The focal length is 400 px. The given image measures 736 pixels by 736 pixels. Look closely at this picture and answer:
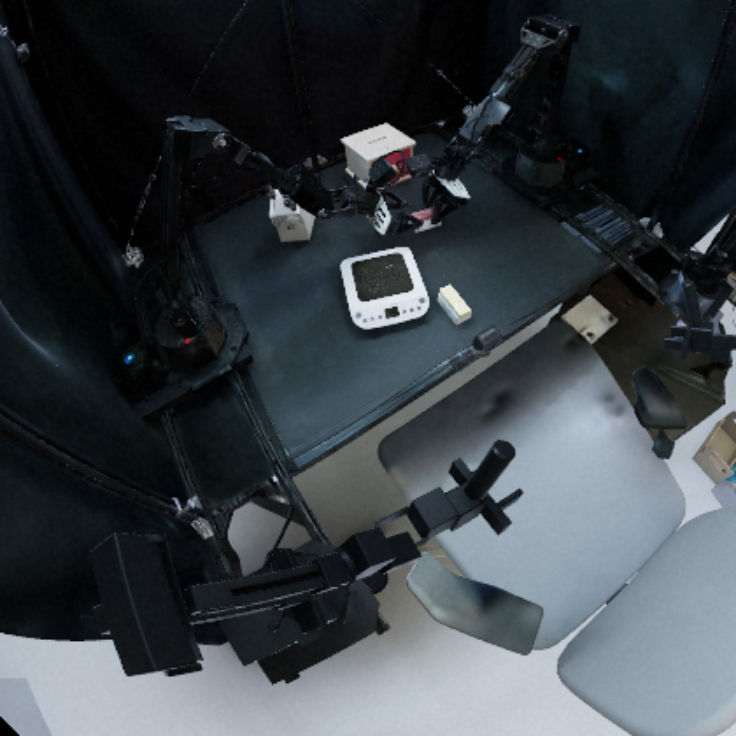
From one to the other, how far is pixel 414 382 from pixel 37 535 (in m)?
0.61

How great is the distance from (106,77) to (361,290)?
765 millimetres

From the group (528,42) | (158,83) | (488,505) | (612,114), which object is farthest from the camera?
(612,114)

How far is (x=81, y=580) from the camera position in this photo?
33.8 centimetres

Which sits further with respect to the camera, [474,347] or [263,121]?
[263,121]

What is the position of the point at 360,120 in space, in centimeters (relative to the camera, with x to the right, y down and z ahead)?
(-4.4, -71.7, 102.4)

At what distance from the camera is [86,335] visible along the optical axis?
0.63 metres

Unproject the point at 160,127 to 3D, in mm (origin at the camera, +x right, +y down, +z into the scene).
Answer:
(-523, -544, 758)

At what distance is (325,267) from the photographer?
879 millimetres

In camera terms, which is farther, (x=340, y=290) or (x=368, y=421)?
(x=340, y=290)

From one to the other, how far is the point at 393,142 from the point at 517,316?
56.5cm

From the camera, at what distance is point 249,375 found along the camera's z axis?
76.6 centimetres

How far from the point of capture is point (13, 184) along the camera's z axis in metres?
0.43

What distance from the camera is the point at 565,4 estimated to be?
621mm

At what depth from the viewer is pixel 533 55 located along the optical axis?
0.57 meters

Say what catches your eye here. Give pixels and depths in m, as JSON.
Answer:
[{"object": "white stove", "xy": [389, 288], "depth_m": 0.784}, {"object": "open cardboard box", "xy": [717, 442], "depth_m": 1.209}]

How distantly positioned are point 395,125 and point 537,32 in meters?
0.59

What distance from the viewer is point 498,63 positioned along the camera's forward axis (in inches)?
36.80
